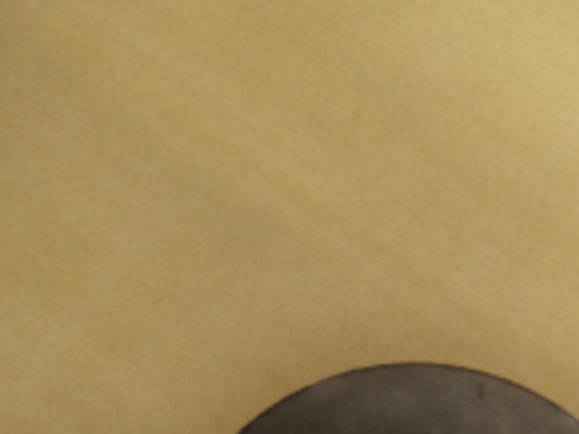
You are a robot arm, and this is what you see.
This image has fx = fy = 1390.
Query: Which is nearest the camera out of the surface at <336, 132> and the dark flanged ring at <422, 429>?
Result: The dark flanged ring at <422, 429>.
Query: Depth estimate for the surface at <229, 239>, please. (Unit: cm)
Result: 13.4 cm.
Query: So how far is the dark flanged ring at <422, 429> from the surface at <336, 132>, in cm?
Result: 4.1 cm.
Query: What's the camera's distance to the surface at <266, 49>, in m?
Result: 0.135 m.
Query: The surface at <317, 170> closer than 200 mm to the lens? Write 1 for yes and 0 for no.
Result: 1
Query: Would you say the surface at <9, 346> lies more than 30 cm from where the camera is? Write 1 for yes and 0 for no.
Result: 0
